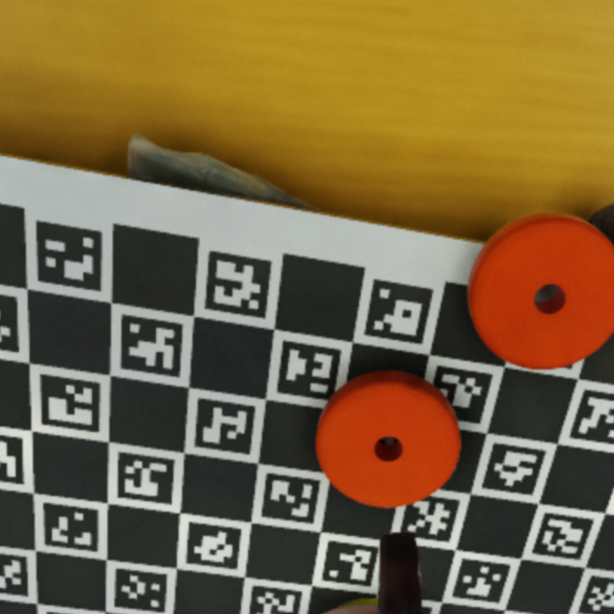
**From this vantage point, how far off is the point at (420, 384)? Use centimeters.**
19.5 cm.

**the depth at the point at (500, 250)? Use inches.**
7.0 in.

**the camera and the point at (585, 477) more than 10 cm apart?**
Yep.

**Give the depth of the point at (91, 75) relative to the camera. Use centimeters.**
20.8 cm.

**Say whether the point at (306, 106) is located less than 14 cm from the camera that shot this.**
Nope.

